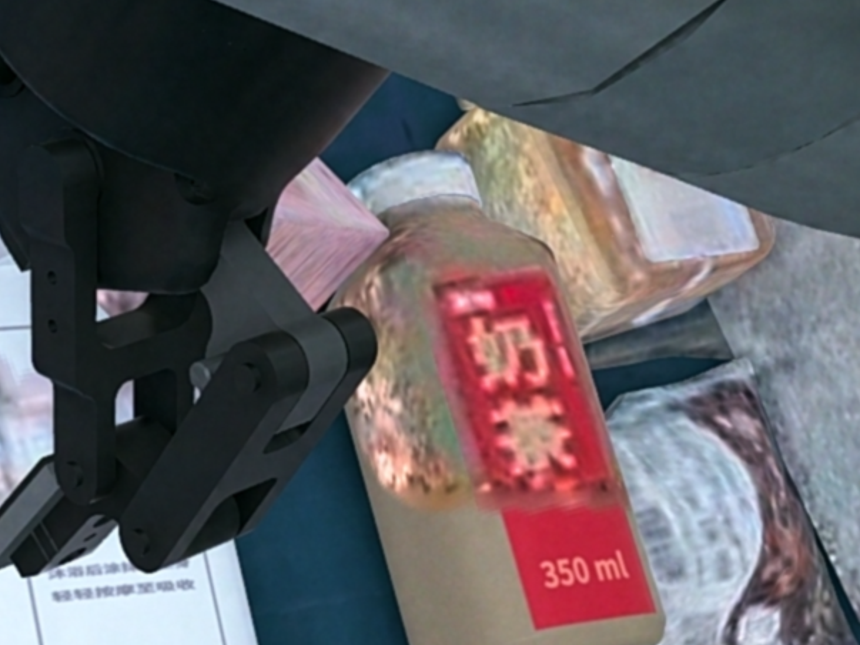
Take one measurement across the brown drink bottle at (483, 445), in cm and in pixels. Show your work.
Real span: about 7.0 cm
Edge pixels: (364, 478), (603, 412)
Span in pixels = sqrt((603 - 364)^2 + (478 - 412)^2) = 248 px
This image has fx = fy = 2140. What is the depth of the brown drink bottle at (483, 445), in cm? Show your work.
Depth = focal length * real span / span in pixels = 2140 * 7.0 / 248 = 60.4 cm
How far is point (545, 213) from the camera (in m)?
0.646
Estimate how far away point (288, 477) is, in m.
0.379
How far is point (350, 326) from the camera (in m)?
0.354
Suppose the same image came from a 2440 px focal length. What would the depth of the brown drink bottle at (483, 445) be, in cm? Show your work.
Depth = focal length * real span / span in pixels = 2440 * 7.0 / 248 = 68.9 cm
